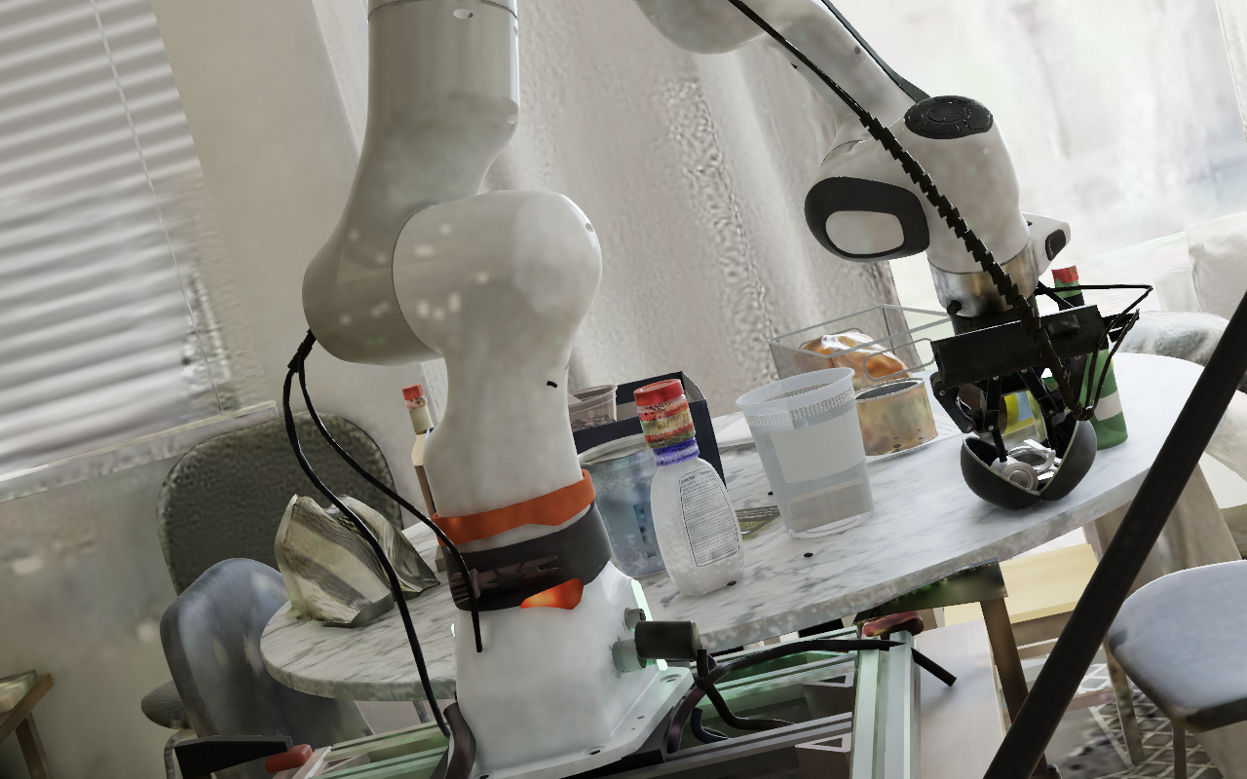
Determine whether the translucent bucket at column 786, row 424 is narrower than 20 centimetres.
yes
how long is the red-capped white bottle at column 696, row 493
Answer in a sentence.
Measured end to end, the red-capped white bottle at column 696, row 493 is approximately 12 centimetres.
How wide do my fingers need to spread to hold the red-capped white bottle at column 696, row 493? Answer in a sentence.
To fit around the red-capped white bottle at column 696, row 493, the fingers should spread 7 centimetres.
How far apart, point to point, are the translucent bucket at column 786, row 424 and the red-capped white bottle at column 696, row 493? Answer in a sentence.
The distance of the translucent bucket at column 786, row 424 from the red-capped white bottle at column 696, row 493 is about 13 centimetres.
